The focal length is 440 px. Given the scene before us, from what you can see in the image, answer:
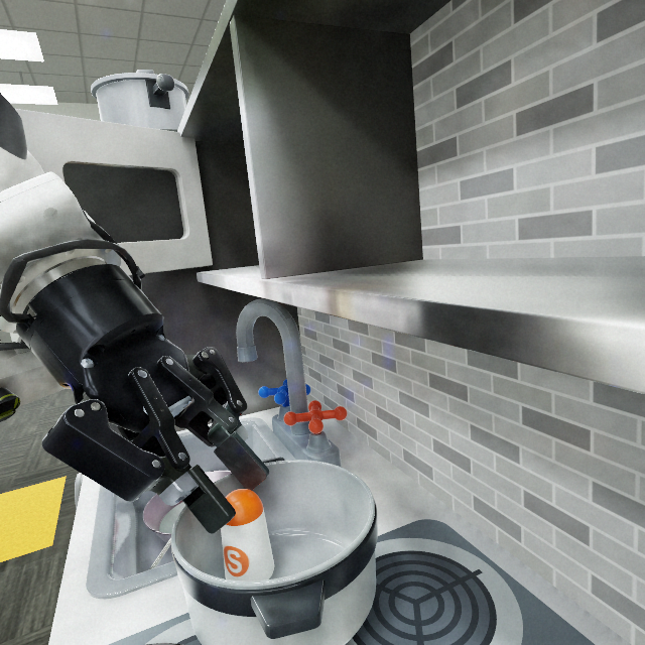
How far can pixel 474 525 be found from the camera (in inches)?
13.04

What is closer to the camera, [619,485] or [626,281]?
[626,281]

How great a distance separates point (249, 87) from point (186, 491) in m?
0.24

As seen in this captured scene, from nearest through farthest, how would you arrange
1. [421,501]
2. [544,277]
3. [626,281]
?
[626,281] → [544,277] → [421,501]

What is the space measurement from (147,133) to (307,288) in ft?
1.23

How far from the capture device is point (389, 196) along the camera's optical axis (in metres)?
0.32

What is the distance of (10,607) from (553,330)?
1.85 m

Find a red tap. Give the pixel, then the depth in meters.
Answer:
(290, 418), 0.425 meters

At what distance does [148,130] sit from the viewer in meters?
0.48

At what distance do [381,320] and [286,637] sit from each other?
17.8cm

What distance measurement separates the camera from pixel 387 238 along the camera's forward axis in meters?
0.32

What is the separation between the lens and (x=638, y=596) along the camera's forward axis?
0.22 metres

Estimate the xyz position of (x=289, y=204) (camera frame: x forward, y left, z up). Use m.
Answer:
(0.288, 0.021, 0.078)

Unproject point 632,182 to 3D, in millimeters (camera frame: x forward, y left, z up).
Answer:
(192, -135, 61)

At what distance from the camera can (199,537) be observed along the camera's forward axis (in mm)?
294

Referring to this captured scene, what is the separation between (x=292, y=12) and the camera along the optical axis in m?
0.26

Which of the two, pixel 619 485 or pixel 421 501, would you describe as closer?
pixel 619 485

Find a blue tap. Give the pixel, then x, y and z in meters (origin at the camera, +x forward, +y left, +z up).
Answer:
(278, 392), at (0.493, 0.049, -0.079)

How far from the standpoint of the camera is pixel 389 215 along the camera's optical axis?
1.046 feet
